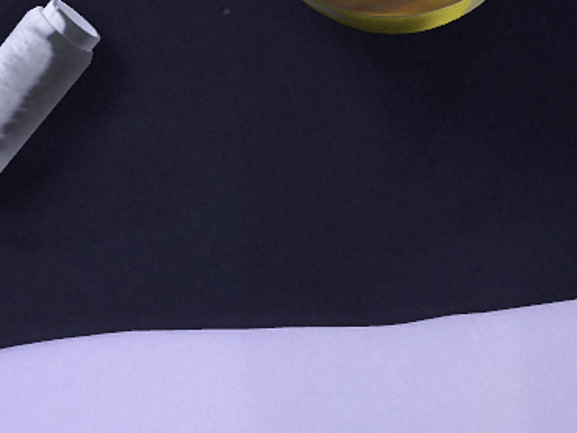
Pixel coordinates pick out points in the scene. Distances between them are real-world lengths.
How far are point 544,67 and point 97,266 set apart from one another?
0.452ft

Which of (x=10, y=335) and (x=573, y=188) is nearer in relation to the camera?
(x=573, y=188)

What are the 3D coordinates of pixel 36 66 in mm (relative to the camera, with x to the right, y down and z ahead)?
(-62, -37, 191)

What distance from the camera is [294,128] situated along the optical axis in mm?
204

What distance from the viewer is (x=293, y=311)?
21.2 cm

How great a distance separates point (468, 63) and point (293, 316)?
3.41 inches

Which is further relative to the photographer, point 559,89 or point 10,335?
point 10,335

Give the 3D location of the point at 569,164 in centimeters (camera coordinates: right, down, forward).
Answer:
(7.8, -1.5, 19.6)

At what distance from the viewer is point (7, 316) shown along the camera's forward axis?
0.730 feet

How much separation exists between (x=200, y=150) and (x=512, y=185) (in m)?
0.09

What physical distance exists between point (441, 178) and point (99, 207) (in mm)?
98

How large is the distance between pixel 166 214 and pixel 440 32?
0.300ft

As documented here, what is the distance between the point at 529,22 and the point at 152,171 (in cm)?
11.1

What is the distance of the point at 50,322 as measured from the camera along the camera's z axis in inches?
8.71

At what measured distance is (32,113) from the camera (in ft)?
0.65

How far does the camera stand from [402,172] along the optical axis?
0.20 m

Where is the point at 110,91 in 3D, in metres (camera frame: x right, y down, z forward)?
(-0.049, -0.034, 0.209)

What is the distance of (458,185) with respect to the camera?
0.20 metres

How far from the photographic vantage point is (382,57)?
198 millimetres

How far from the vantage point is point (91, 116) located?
0.21 metres
